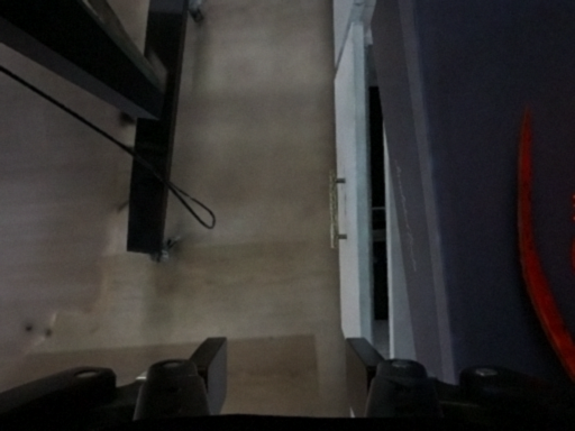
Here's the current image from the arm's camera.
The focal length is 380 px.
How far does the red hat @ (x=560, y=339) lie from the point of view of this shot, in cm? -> 16.7 cm
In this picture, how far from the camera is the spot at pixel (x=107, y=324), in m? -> 0.933 m
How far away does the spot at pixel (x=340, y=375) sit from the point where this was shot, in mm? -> 920 mm
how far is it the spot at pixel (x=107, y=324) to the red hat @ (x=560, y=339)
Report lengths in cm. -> 97.3 cm
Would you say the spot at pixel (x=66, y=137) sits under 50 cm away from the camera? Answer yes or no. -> no
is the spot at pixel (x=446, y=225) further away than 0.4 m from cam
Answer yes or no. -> no
